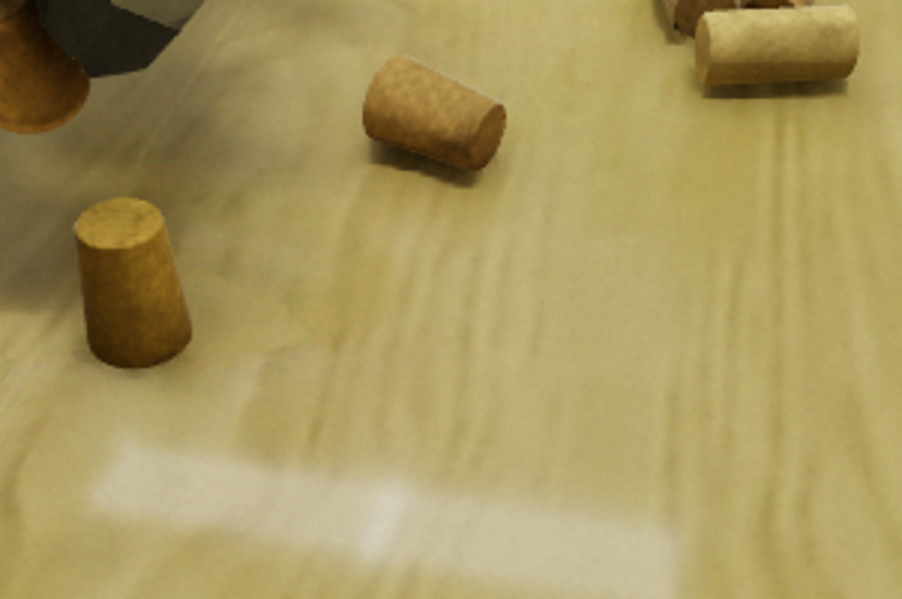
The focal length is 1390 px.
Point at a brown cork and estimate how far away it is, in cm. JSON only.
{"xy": [139, 309], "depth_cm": 28.3}
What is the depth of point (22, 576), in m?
0.253
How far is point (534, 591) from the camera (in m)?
0.249
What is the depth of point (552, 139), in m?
0.358
